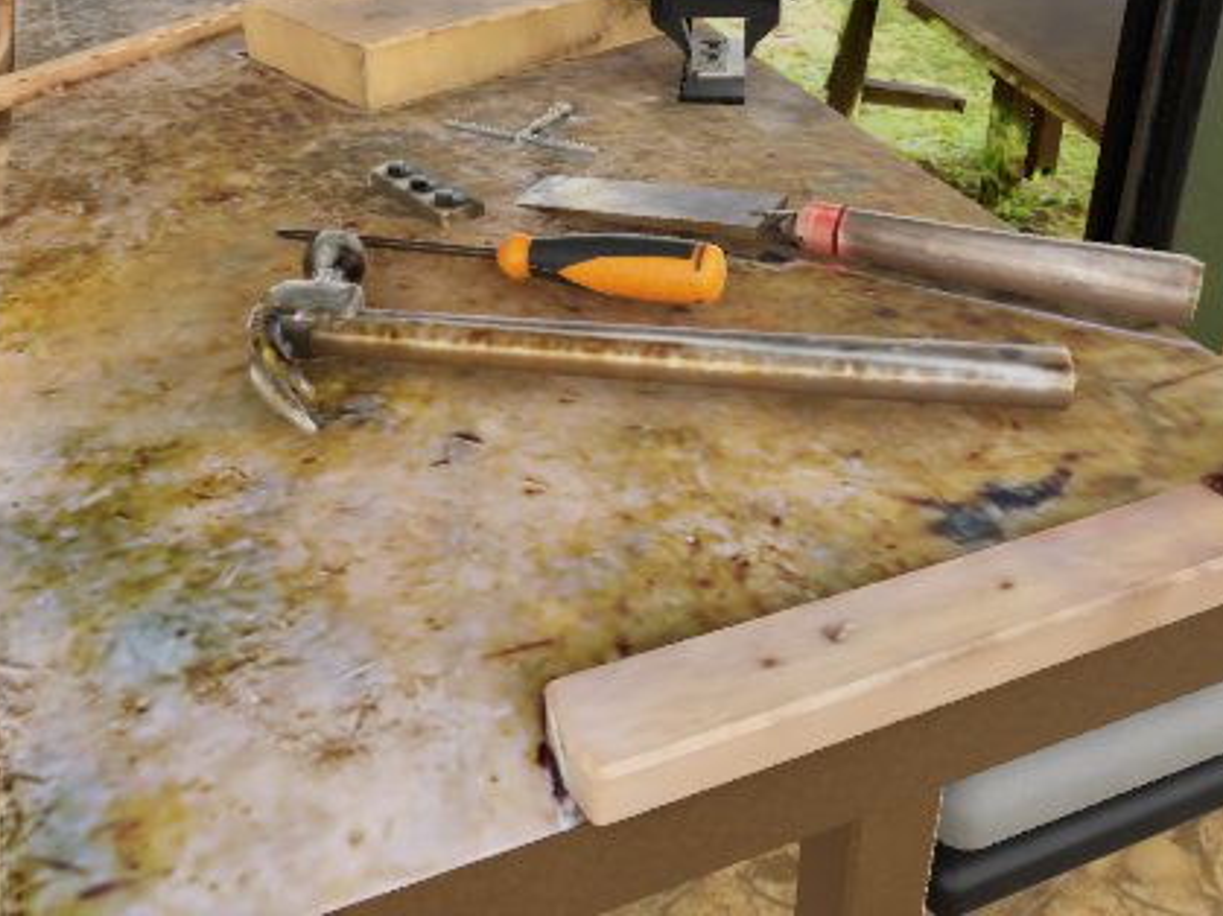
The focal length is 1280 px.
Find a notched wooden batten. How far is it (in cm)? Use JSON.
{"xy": [737, 695], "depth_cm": 35.8}
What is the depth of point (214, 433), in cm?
50.6
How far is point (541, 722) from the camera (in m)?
0.377
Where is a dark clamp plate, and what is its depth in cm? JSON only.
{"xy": [448, 205], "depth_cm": 66.9}
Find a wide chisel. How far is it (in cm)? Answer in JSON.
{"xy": [1014, 255], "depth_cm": 59.5}
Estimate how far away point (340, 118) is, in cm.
81.2
